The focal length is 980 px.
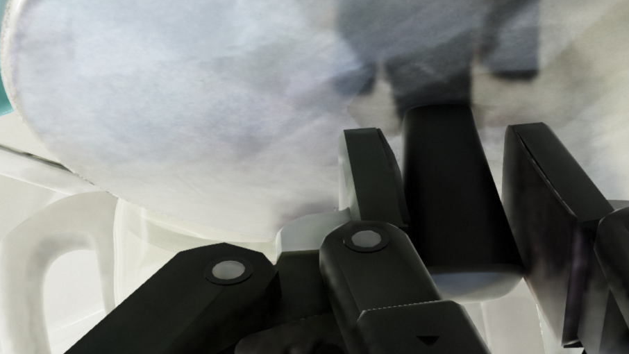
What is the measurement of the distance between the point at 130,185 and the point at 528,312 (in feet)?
1.45

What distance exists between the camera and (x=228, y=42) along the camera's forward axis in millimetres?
150

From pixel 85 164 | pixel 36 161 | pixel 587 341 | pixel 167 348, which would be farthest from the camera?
pixel 36 161

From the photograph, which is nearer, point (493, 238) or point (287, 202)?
point (493, 238)

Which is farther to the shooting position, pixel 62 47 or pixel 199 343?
pixel 62 47

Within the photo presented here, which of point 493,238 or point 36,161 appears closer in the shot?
point 493,238

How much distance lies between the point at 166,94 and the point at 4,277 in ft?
1.03

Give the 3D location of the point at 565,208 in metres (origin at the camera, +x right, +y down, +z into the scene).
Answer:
(0.035, 0.004, 0.140)

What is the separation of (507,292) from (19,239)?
33.4 cm

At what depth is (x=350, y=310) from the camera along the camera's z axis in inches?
4.41

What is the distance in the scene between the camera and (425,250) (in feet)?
0.51

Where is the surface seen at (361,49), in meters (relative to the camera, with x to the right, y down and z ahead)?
(0.007, -0.020, 0.153)

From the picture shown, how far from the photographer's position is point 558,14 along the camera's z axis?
0.485ft

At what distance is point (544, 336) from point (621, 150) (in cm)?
27.0

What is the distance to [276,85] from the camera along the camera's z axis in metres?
0.16

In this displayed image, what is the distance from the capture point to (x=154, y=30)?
0.483 feet

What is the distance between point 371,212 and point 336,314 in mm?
25

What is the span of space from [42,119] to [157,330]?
7.6 centimetres

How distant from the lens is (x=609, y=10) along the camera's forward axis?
148 millimetres

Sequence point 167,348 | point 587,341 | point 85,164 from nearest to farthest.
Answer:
point 167,348, point 587,341, point 85,164

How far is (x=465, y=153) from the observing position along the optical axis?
16.7 centimetres

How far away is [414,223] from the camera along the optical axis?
0.526 feet

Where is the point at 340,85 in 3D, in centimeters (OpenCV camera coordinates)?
(0.4, -1.5, 16.2)
